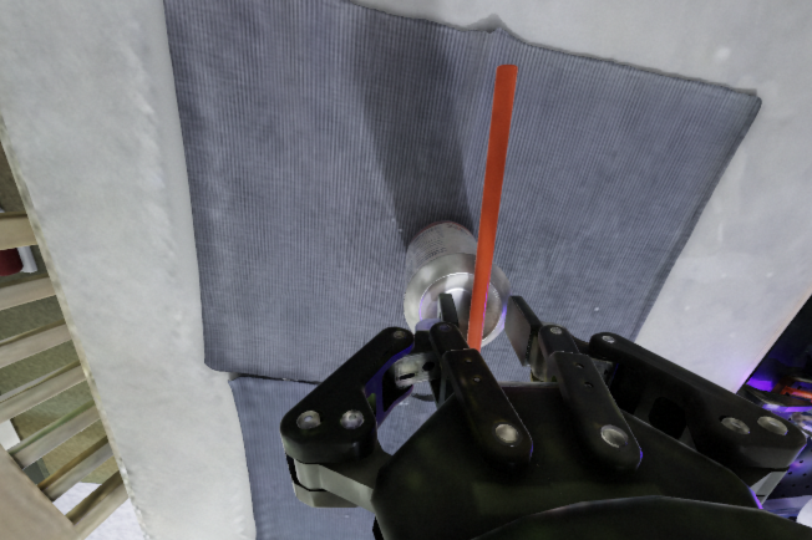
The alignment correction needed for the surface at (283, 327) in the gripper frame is 17.4cm left and 8.0cm down.
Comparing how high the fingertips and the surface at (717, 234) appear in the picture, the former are lower.
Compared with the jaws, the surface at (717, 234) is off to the right.
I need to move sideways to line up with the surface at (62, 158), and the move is 31.9cm left.
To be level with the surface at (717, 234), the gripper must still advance 13.4cm.
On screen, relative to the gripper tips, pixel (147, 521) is lower.
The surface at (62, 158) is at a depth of 24.6cm.
